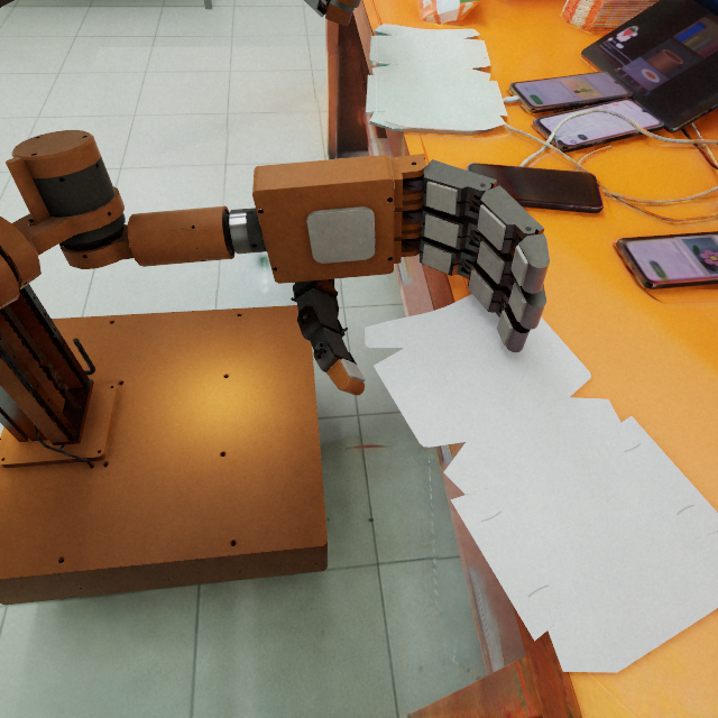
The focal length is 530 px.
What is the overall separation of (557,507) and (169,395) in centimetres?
88.8

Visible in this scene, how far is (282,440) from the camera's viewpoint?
1.055 meters

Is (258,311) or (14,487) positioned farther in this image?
(258,311)

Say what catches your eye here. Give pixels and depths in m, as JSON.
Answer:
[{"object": "white cardboard box blank", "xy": [535, 507], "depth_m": 0.408}, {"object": "phone", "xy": [559, 94], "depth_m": 0.788}, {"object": "flat cardboard blanks", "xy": [421, 57], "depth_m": 0.849}]

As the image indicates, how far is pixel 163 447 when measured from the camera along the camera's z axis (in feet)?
3.396

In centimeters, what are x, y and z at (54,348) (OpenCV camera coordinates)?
(-54.3, -1.9, 94.5)

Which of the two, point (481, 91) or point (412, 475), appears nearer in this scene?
point (481, 91)

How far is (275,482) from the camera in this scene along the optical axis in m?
1.000

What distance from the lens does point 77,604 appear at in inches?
44.98

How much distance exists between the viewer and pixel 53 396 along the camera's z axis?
38.49 inches

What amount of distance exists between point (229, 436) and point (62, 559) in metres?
0.345

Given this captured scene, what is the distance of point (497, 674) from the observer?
0.499 m

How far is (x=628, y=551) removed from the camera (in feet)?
1.281

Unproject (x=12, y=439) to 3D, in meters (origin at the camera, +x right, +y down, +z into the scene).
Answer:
(-0.662, 0.154, 1.015)

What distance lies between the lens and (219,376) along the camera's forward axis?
1.141 meters

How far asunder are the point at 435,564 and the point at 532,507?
89.4cm

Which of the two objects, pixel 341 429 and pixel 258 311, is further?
pixel 341 429

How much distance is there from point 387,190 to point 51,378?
2.456 feet
